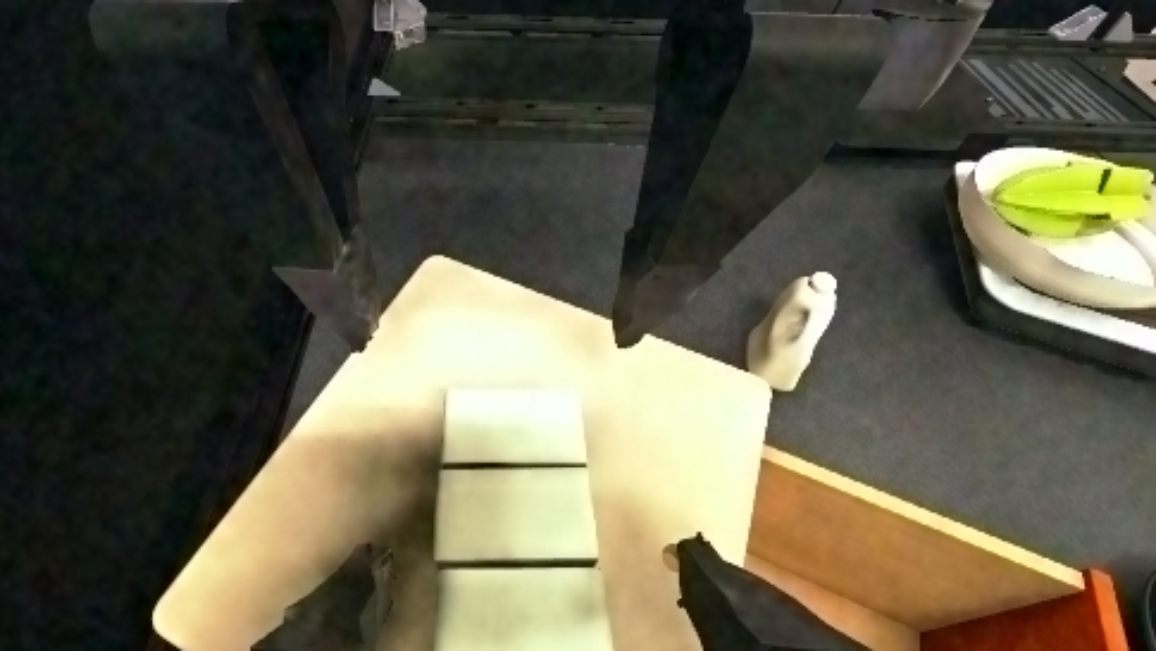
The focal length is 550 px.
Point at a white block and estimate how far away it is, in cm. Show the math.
Location: (511, 635)
Endpoints: (433, 636), (612, 636)
Span in pixels = 612 − 433 = 179 px
Real span ≈ 3.7 cm
Depth = focal length × real span ÷ span in pixels = 550 × 3.7 ÷ 179 = 11.4 cm
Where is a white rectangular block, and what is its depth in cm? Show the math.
Location: (561, 525)
Endpoints: (434, 520), (593, 516)
Span in pixels = √((593 − 434)² + (520 − 516)²) = 159 px
Real span ≈ 3.7 cm
Depth = focal length × real span ÷ span in pixels = 550 × 3.7 ÷ 159 = 12.8 cm
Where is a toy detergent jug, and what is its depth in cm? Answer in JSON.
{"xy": [775, 351], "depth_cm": 29.4}
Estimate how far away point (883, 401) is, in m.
0.31
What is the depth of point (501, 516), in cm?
12.6
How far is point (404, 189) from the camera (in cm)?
42.4
